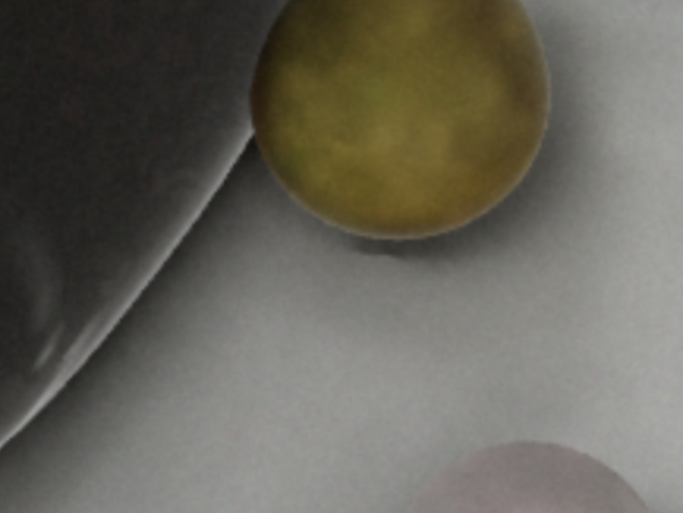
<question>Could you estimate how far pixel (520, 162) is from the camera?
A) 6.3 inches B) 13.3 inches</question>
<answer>B) 13.3 inches</answer>
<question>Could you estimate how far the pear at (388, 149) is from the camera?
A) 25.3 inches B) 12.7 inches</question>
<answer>B) 12.7 inches</answer>
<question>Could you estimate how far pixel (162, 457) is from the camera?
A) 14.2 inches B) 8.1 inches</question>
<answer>A) 14.2 inches</answer>
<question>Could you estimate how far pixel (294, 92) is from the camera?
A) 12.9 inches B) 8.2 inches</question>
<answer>A) 12.9 inches</answer>
